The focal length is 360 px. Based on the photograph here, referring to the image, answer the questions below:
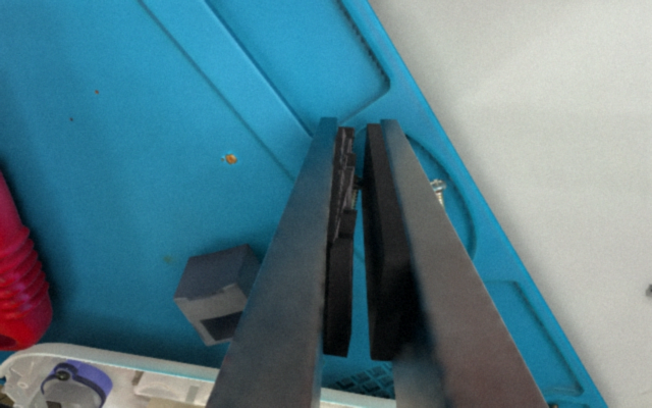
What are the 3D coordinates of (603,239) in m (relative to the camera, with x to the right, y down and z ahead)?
(0.089, 0.011, 0.114)

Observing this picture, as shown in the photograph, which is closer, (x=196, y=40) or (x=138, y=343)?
(x=196, y=40)

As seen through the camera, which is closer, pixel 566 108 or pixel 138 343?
pixel 566 108

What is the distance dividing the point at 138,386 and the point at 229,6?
0.147 metres

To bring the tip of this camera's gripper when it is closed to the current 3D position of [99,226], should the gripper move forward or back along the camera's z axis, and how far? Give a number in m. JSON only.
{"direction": "forward", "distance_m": 0.035}

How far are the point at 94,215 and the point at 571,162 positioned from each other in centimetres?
14.8

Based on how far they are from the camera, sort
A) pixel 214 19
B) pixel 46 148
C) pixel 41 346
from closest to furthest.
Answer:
pixel 214 19 → pixel 46 148 → pixel 41 346

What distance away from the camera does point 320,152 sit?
0.207 ft

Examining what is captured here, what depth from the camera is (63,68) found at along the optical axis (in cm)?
9.3

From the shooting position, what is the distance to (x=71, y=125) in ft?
0.332

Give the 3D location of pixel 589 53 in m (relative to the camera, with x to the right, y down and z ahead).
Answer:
(0.065, -0.037, 0.087)

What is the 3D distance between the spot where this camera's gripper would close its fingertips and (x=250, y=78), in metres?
0.034

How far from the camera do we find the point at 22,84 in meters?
0.096

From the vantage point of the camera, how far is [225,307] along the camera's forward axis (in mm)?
112

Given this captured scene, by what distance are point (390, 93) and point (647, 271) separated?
0.110m

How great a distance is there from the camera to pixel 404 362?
4.0cm

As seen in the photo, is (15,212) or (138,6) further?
(15,212)

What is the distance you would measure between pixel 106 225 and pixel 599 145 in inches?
6.02

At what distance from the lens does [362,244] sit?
0.376 ft

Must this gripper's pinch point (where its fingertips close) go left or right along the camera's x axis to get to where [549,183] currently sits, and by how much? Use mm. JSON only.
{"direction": "right", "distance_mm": 59}

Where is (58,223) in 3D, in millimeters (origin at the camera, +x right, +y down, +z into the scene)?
(-90, 7, 120)

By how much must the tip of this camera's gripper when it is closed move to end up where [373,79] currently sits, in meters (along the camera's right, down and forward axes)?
(0.005, -0.021, 0.005)

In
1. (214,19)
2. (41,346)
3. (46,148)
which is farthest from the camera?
(41,346)

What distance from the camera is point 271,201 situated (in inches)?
4.34

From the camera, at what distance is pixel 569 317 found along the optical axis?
0.437 feet

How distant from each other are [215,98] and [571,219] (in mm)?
113
